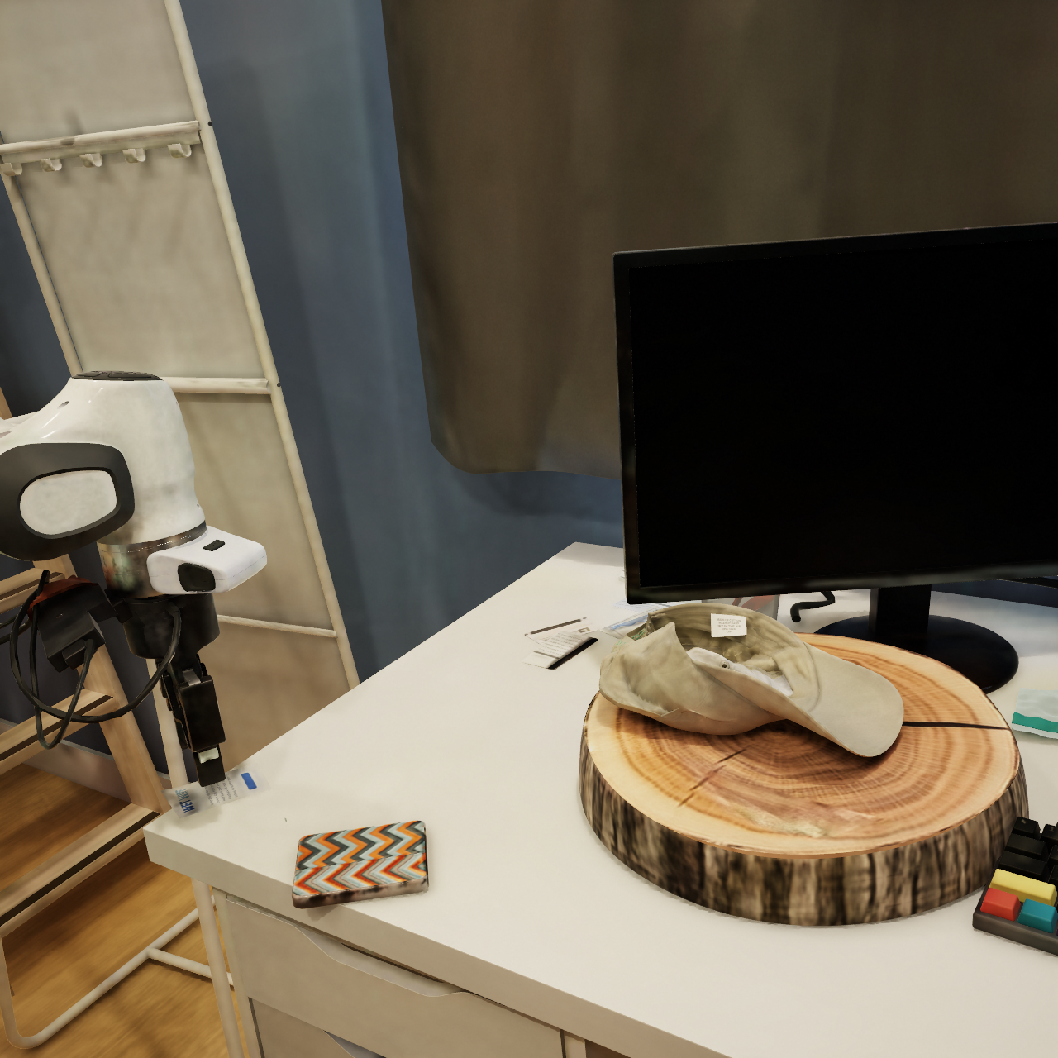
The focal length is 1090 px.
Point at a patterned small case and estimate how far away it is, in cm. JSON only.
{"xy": [403, 869], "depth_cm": 83.4}
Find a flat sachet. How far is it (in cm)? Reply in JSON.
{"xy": [179, 802], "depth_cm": 97.0}
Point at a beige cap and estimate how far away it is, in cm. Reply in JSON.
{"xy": [685, 675], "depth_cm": 85.0}
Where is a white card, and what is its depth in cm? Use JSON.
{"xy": [568, 643], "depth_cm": 121.4}
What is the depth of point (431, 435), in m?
1.508
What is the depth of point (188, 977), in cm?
184.6
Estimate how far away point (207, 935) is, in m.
1.379
